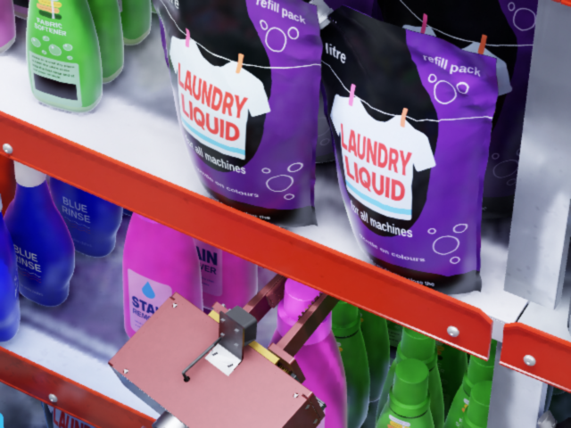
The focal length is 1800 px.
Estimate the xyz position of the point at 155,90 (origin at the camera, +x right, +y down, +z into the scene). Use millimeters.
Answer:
(-111, -105, 1534)

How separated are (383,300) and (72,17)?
0.339 meters

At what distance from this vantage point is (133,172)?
1.434 metres

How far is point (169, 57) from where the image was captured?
1.368m

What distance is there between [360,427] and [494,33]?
0.510m

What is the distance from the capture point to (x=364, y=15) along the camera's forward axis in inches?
48.73

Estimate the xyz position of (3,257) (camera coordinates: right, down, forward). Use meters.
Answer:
(-0.264, 0.040, 1.683)

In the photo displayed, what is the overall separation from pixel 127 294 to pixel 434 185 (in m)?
0.517

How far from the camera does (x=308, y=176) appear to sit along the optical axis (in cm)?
136.8

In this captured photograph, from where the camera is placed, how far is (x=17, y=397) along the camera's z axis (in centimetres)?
213.1

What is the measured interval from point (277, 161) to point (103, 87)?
250 mm

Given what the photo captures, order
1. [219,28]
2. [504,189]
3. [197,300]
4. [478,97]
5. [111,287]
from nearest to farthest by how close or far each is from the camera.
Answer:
[478,97], [219,28], [504,189], [197,300], [111,287]

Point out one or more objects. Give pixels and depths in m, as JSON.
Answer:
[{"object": "dark pouch", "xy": [417, 160], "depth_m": 1.268}, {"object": "blue bottle", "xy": [53, 243], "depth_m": 1.723}]

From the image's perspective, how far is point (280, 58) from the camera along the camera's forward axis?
1.283 metres

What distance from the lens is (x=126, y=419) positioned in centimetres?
169.2

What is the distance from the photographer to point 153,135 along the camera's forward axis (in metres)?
1.492

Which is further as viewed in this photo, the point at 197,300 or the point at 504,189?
the point at 197,300

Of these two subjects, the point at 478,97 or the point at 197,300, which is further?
the point at 197,300
